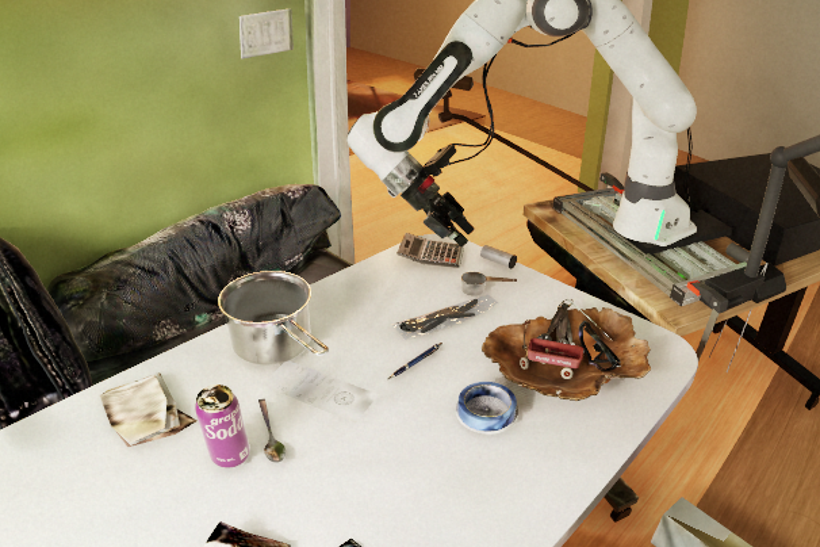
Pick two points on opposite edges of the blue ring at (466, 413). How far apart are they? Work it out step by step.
Actual span: about 9.3 cm
Edges: (457, 406), (515, 406)
Apparent span = 515 - 457 = 58 px
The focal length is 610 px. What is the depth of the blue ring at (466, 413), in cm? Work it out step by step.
Depth = focal length * actual span / apparent span = 610 * 9.3 / 58 = 97.8 cm
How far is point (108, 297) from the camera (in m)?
1.30
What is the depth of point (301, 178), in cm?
188.2
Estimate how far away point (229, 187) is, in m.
1.69
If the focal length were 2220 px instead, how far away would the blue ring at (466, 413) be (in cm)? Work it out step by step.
Depth = focal length * actual span / apparent span = 2220 * 9.3 / 58 = 356.0 cm
